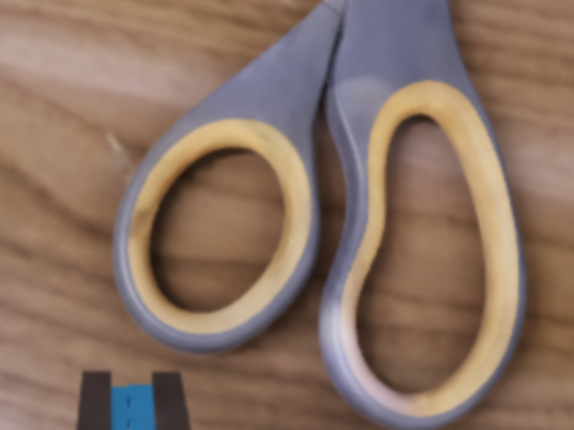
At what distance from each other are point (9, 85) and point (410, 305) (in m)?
0.10

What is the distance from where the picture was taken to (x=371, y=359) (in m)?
0.21

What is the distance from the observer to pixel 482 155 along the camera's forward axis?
0.708 feet

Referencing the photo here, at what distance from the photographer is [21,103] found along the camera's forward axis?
0.21 metres

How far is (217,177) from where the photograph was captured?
0.22m

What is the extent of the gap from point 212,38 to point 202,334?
6.8 cm

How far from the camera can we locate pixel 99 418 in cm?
11.5

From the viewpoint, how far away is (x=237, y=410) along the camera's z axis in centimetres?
20.8

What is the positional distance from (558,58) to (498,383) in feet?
0.24

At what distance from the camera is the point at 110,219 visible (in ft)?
0.69

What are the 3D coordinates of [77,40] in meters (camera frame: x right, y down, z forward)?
(-0.047, -0.039, 0.216)

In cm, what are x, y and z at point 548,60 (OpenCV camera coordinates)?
(5.8, -3.5, 23.6)

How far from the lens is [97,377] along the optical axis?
121 millimetres

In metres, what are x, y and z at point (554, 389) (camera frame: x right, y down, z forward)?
(0.054, 0.035, 0.221)

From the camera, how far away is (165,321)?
19.7 centimetres
